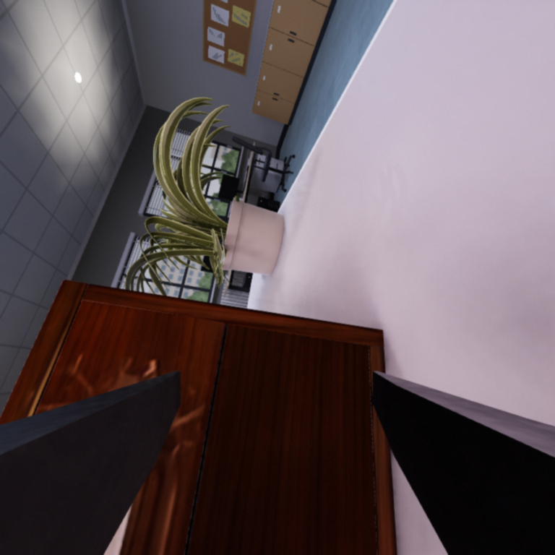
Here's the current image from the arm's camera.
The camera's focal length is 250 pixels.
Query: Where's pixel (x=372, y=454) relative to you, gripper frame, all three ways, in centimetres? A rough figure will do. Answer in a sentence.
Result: It's 6 cm right, 8 cm down and 8 cm forward.
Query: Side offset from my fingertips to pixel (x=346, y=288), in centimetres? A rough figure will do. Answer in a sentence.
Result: It's 7 cm right.
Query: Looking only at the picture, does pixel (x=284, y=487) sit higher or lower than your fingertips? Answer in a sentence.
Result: In the picture, pixel (x=284, y=487) appears lower than the fingertips.
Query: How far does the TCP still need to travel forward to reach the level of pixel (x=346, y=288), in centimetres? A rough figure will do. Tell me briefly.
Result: Estimated 18 cm.
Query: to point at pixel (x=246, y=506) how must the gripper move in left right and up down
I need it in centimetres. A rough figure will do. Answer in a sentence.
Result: Go 2 cm left and 9 cm down.
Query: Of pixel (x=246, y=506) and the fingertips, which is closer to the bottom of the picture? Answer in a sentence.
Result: Pixel (x=246, y=506) is closer to the bottom edge than the fingertips.
